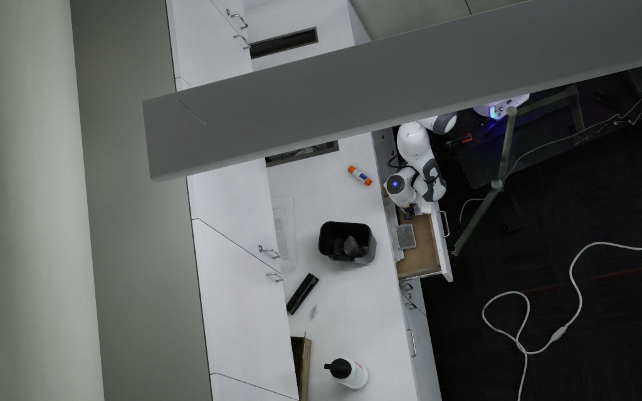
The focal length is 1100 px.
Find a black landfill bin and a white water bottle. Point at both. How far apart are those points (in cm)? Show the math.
Black landfill bin: pixel (365, 235), depth ≈ 412.9 cm
White water bottle: pixel (355, 378), depth ≈ 383.9 cm
Gap in the image plane ≈ 49.1 cm
Depth gap = 412.9 − 383.9 = 29.0 cm
Distance = √(gap in the image plane² + depth gap²) = √(49.1² + 29.0²) = 57.0 cm
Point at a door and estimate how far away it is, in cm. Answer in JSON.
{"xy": [267, 344], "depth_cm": 336.7}
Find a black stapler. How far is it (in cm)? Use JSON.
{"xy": [302, 294], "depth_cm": 411.3}
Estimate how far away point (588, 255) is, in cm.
476.4
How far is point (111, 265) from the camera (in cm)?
303.5
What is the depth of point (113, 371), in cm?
294.8
